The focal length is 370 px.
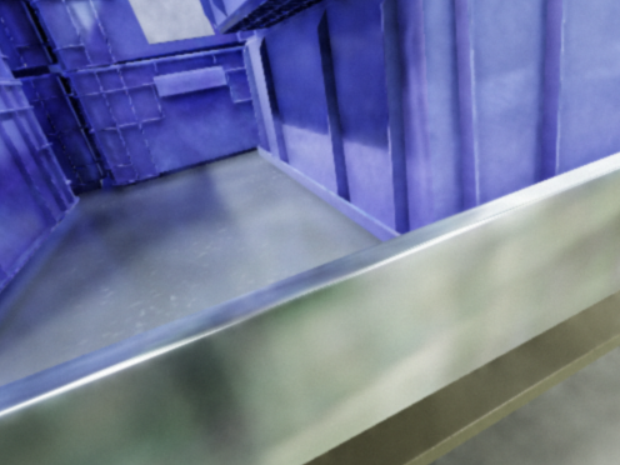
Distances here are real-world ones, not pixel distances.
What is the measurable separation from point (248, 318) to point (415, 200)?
0.146m

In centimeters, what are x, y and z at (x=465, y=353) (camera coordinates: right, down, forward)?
(9.2, 7.1, 21.0)

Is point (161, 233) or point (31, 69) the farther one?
point (31, 69)

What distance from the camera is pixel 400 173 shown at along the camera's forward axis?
9.60 inches

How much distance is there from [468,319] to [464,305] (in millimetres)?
11

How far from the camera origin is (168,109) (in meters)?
0.587

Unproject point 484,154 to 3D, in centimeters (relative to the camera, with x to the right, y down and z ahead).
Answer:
(11.2, -5.0, 22.9)

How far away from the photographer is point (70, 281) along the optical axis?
0.331m

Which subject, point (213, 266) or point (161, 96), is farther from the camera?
point (161, 96)

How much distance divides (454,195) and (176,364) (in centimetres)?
18.3

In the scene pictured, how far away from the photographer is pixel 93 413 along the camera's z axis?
0.459ft

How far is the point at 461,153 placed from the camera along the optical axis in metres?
0.222

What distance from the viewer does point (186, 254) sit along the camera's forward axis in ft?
1.098

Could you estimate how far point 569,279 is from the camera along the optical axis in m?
0.223

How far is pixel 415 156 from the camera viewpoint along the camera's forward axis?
0.755 ft

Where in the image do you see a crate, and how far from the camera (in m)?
(124, 110), 0.562 m

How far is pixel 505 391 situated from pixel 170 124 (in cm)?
61.5

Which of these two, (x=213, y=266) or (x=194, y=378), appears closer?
(x=194, y=378)
